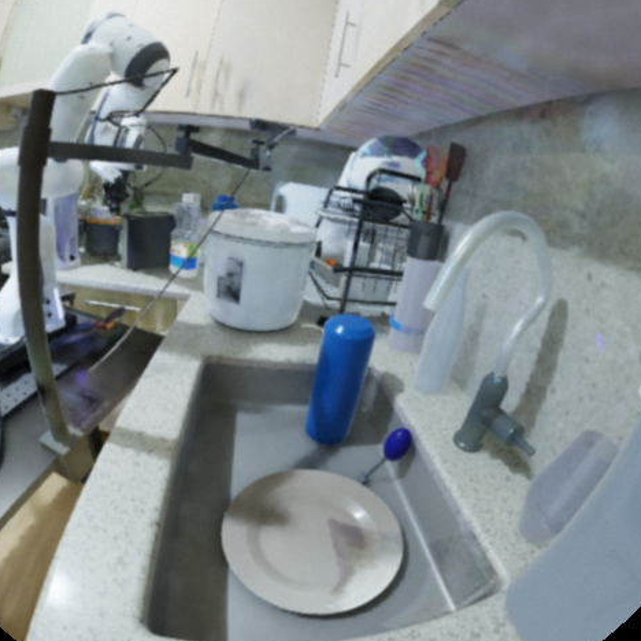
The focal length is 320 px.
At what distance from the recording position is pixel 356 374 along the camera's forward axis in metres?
0.549

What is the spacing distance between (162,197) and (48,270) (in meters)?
0.918

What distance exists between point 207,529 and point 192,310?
54.2cm

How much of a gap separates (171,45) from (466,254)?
1.322 meters

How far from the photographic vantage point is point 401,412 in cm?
55.7

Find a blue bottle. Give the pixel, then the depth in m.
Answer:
(340, 388), 0.553 m

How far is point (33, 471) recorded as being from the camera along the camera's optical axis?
0.969 ft

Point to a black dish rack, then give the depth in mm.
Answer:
(311, 292), 961 mm

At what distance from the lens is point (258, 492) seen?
0.453 meters

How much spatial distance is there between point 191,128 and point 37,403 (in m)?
0.541

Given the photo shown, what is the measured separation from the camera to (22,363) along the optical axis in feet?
1.514

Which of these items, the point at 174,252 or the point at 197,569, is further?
the point at 174,252

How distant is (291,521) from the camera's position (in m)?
0.428

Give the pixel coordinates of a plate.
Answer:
[311,547]

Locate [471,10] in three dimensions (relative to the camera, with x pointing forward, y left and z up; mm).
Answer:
(207, -178, 335)

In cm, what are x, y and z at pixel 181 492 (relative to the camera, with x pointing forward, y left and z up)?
(42.5, 21.1, -27.6)

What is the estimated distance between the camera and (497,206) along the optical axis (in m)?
0.535

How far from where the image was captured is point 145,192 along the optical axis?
126.4cm

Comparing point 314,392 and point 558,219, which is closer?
point 558,219

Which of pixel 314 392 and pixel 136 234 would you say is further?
pixel 136 234

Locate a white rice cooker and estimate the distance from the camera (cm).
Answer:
[249,284], 66.5 cm
